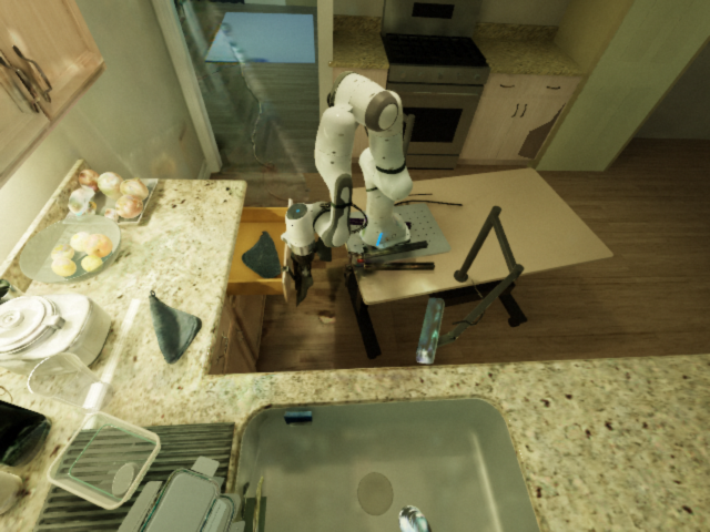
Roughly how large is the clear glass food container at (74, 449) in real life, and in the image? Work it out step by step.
Physical size ≈ 20.5 cm
Edges: (68, 441), (143, 478)
Apparent size = sqrt((143 - 68)^2 + (478 - 441)^2) = 84 px
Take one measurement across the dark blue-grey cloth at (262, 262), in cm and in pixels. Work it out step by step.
Physical size ≈ 14.7 cm
Edges: (254, 272), (276, 247)
Apparent size = sqrt((276 - 254)^2 + (272 - 247)^2) = 33 px
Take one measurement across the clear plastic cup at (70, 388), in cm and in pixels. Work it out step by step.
Physical size ≈ 11.4 cm
Edges: (64, 404), (81, 361)
Apparent size = sqrt((81 - 64)^2 + (404 - 361)^2) = 46 px
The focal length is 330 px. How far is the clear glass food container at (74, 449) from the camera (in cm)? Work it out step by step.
Distance from the camera = focal length * physical size / apparent size = 330 * 20.5 / 84 = 80.5 cm
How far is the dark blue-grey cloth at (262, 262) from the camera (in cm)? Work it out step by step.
Distance from the camera = focal length * physical size / apparent size = 330 * 14.7 / 33 = 147.0 cm
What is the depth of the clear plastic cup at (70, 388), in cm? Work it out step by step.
Distance from the camera = focal length * physical size / apparent size = 330 * 11.4 / 46 = 81.8 cm
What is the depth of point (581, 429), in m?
0.951
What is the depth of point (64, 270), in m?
1.099
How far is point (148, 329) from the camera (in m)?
1.053
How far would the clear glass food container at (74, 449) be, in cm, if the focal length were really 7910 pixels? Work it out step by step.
Distance from the camera = focal length * physical size / apparent size = 7910 * 20.5 / 84 = 1930.4 cm
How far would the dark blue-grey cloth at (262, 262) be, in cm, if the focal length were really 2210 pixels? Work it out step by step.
Distance from the camera = focal length * physical size / apparent size = 2210 * 14.7 / 33 = 984.5 cm
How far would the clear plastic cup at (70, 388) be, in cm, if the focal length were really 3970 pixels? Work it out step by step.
Distance from the camera = focal length * physical size / apparent size = 3970 * 11.4 / 46 = 983.9 cm
